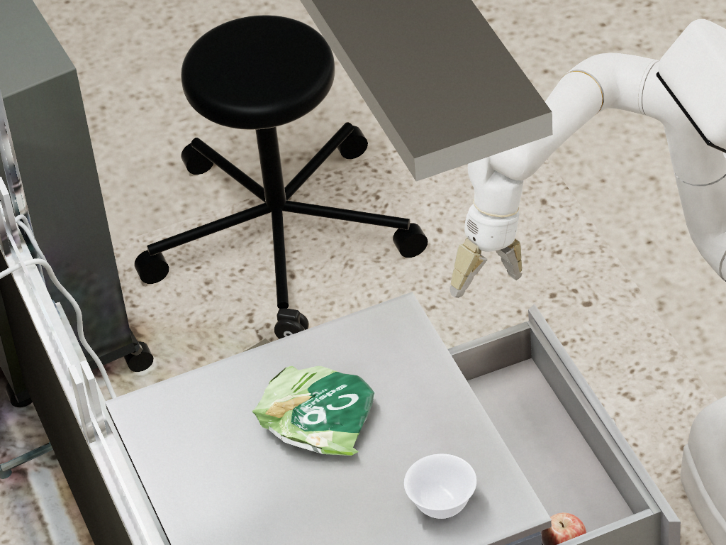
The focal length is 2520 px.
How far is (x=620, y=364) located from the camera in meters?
5.551

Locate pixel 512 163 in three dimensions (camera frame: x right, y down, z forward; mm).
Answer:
(252, -183, 4242)

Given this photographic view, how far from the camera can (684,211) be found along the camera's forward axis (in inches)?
185.20

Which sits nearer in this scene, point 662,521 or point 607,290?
point 662,521

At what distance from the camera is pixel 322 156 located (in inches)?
234.00

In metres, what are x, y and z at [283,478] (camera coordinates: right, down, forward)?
(-0.137, 0.358, 4.368)

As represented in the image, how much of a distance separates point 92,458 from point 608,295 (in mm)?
1554

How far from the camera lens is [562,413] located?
15.498 feet

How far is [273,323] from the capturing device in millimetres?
5716

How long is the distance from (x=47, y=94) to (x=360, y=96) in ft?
4.552

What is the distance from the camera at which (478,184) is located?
4.297m

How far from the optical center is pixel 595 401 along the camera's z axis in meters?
4.620

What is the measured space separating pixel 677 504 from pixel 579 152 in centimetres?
110.2

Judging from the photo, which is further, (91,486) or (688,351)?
(688,351)

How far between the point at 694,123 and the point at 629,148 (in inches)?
70.53

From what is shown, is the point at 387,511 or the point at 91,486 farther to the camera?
the point at 91,486

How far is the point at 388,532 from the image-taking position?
4.268m

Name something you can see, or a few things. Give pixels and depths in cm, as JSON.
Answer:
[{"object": "green chip bag", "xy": [311, 399], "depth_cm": 441.1}, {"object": "white bowl", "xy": [436, 479], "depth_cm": 431.0}]
